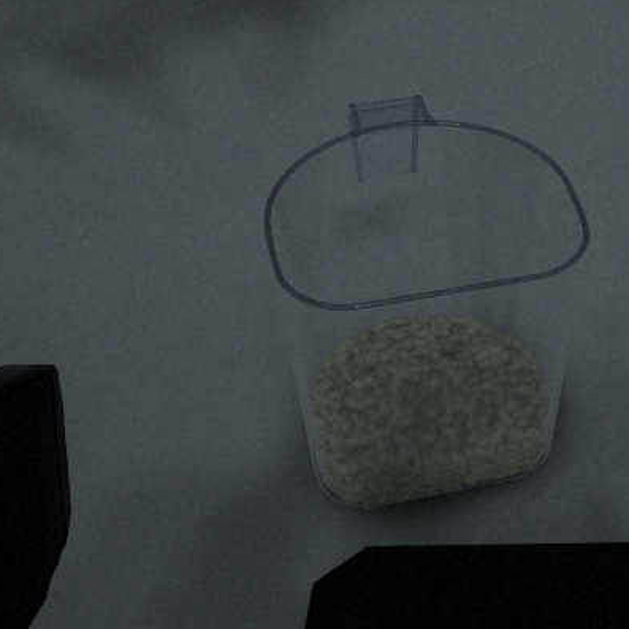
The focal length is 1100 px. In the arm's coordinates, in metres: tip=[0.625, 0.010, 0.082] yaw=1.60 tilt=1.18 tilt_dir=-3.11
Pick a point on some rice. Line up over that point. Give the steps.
Rice: pixel (384, 499)
Going straight down, the gripper lands: below the image
Error right in the image ≈ -0.022 m
Error up in the image ≈ 0.079 m
Image right, in the arm's axes = (cos(yaw), sin(yaw)) = (cos(1.60), sin(1.60)) = (-0.029, 1.000)
Image up, in the arm's axes = (-sin(yaw), cos(yaw)) = (-1.000, -0.029)
Move = error right * image right + error up * image up = -0.022 * (-0.029, 1.000) + 0.079 * (-1.000, -0.029) = (-0.078, -0.024) m
Goal = tip + move = (0.625, 0.010) + (-0.078, -0.024) = (0.547, -0.014) m
Length of the move = sqrt((-0.078)^2 + (-0.024)^2) = 0.082 m
Lined up before moving (within 0.02 m)? 0.082 >= 0.02, so no
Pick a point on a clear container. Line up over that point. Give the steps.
Clear container: pixel (390, 365)
Going straight down, the gripper lands: below the image
Error right in the image ≈ -0.018 m
Error up in the image ≈ 0.076 m
Image right, in the arm's axes = (cos(yaw), sin(yaw)) = (cos(1.60), sin(1.60)) = (-0.029, 1.000)
Image up, in the arm's axes = (-sin(yaw), cos(yaw)) = (-1.000, -0.029)
Move = error right * image right + error up * image up = -0.018 * (-0.029, 1.000) + 0.076 * (-1.000, -0.029) = (-0.075, -0.020) m
Goal = tip + move = (0.625, 0.010) + (-0.075, -0.020) = (0.550, -0.010) m
Length of the move = sqrt((-0.075)^2 + (-0.020)^2) = 0.078 m
Lined up before moving (within 0.02 m)? 0.078 >= 0.02, so no
